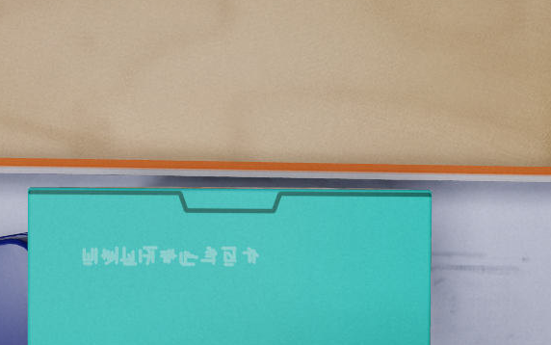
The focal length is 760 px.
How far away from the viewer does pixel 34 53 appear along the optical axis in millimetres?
218

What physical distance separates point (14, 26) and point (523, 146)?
0.149m

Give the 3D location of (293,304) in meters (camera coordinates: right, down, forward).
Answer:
(0.003, 0.021, 0.121)

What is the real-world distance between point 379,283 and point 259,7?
118 millimetres

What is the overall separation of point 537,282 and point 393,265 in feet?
0.358

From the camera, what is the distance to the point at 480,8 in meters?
0.218

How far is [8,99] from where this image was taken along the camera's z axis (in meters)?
0.218

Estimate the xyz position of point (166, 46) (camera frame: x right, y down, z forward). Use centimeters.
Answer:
(-3.1, -3.6, 21.8)

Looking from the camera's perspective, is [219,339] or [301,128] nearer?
[219,339]

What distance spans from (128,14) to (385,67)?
0.075 m

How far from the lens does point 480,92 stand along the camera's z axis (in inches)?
8.57

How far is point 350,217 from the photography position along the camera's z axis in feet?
0.399

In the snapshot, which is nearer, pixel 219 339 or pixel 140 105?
pixel 219 339

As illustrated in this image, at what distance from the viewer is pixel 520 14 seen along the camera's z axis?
0.218m

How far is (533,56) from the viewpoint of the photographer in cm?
21.8

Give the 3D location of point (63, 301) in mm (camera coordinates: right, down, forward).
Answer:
(-34, 21, 121)

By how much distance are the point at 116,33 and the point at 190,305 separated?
0.390ft

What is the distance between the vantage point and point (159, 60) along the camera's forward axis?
21.8 cm

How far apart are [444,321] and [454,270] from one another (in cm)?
1.5

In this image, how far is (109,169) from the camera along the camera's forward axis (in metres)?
0.170
